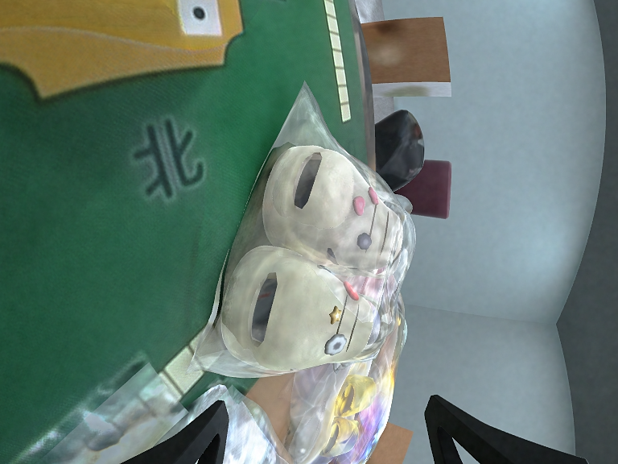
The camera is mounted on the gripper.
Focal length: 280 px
Gripper needs to face the spot at x=238, y=270. What's the shift across and up/down?
=> Roughly 2.6in left and 0.7in up.
how far left or right do the fingers have to go to be in line with the spot at x=359, y=333
=> Should be 1.7in right.
Would a 9in advance of the TCP along its approach vector fall short of the spot at x=251, y=263?
=> no
In order to align with the spot at x=251, y=263, should the arm translate left or right?
=> Hmm, left.
Report the spot at x=251, y=263's offset above or below the gripper's aim line in the gripper frame.
=> Shift 0.9in up to line up.
Ignoring left-right and up-down, how far ahead of the fingers along the gripper's pointing direction is the spot at x=359, y=333?
=> 6.2in or so.
Estimate how much forward motion is left before the fingertips draw level with the spot at x=238, y=270.
=> Roughly 4.8in.
